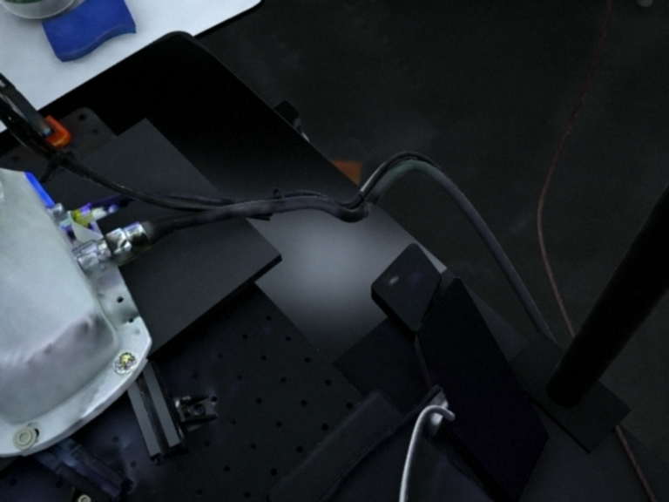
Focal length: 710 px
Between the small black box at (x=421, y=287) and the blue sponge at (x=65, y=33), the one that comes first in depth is the small black box.
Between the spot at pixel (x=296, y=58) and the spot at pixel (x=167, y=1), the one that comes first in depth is the spot at pixel (x=167, y=1).
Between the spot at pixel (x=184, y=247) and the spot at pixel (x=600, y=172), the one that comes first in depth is the spot at pixel (x=184, y=247).
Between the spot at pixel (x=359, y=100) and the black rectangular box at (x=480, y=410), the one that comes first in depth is the black rectangular box at (x=480, y=410).
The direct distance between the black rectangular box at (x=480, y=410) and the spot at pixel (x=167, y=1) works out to 73.4 centimeters.
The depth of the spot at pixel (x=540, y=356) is 57.9 centimeters.
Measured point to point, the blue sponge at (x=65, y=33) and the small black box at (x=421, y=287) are 63.4 centimeters apart.
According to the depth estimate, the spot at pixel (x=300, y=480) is 51.4 centimeters from the camera.
